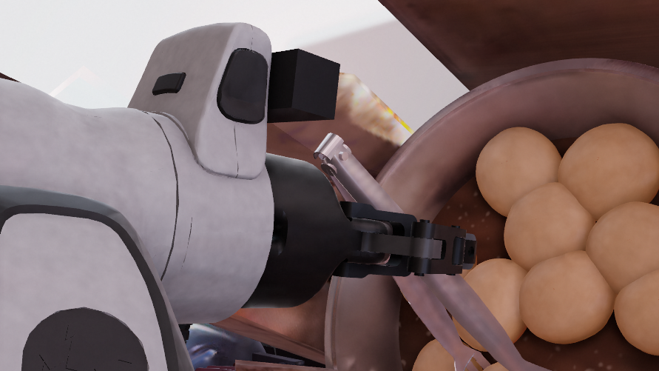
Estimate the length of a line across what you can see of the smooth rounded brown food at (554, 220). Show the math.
True size ≈ 7.0 cm
Edge pixels: (504, 239), (585, 209)
Apparent size = √((585 − 504)² + (239 − 209)²) = 86 px
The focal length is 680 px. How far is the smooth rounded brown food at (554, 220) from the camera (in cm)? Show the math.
Depth = focal length × true size / apparent size = 680 × 7.0 / 86 = 55.3 cm
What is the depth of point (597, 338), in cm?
51.0
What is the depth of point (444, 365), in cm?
55.1
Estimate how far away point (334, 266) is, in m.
0.32
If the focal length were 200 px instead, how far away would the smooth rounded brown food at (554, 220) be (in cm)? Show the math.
Depth = focal length × true size / apparent size = 200 × 7.0 / 86 = 16.3 cm
